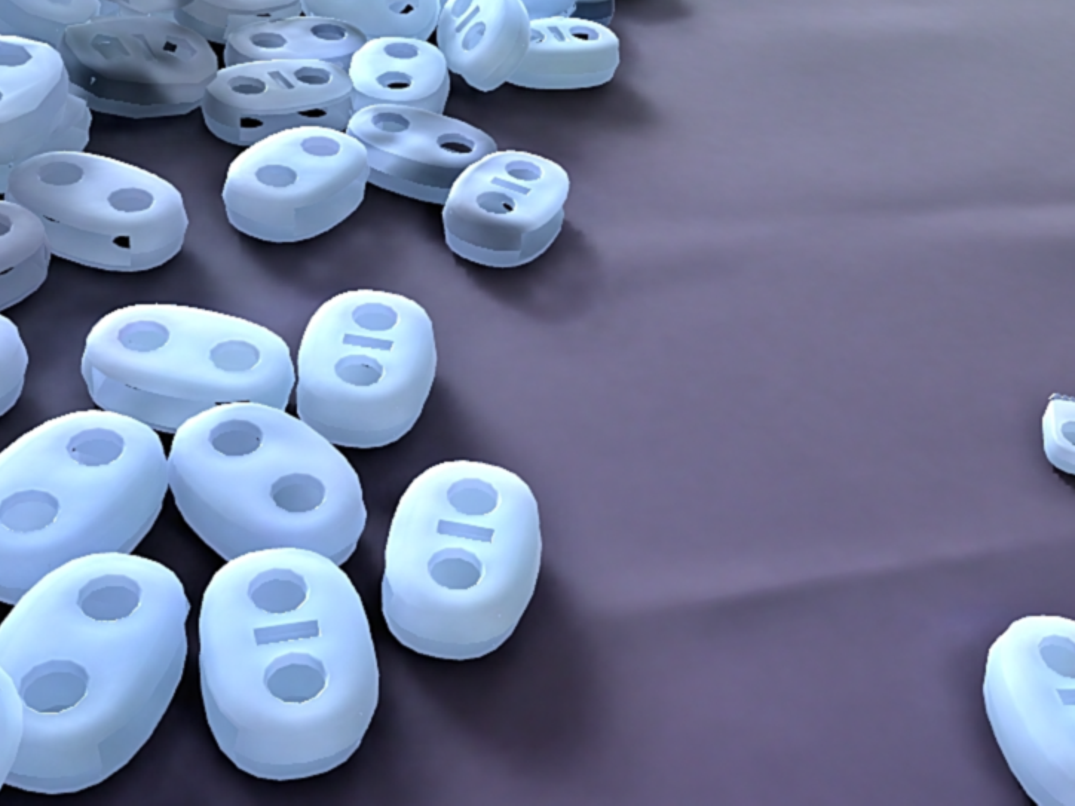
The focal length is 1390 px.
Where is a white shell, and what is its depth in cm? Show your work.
Pixel: (250, 686)
Endpoints: (200, 675), (374, 650)
Apparent size = sqrt((374 - 200)**2 + (675 - 650)**2) = 176 px
Physical size ~ 1.5 cm
Distance = focal length * physical size / apparent size = 1390 * 1.5 / 176 = 11.8 cm
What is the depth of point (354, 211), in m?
0.20
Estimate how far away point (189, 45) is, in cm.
20.2
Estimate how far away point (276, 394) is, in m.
0.15
